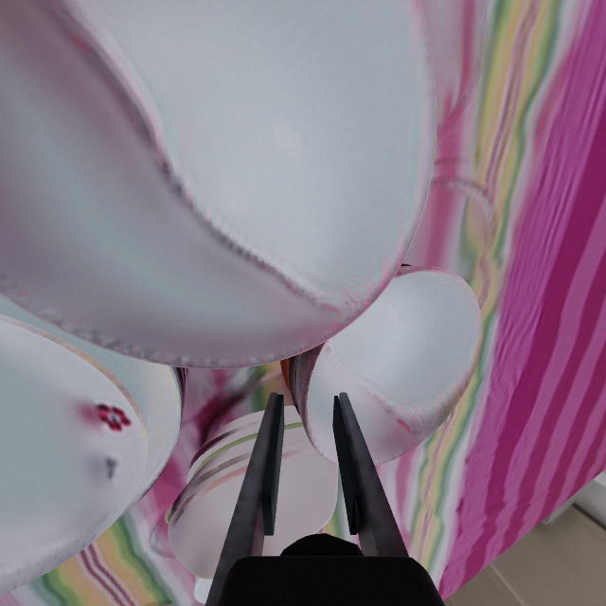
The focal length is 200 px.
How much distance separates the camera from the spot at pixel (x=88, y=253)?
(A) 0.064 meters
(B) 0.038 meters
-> (A) 0.064 meters
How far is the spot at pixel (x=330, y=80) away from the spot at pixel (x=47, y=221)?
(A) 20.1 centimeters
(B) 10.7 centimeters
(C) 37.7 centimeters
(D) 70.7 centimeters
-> (B) 10.7 centimeters
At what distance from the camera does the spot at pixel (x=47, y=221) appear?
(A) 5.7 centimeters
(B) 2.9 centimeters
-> (A) 5.7 centimeters
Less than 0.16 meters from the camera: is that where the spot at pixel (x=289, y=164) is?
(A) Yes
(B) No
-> (A) Yes
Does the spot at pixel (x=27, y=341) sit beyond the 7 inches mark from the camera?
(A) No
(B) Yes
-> (A) No
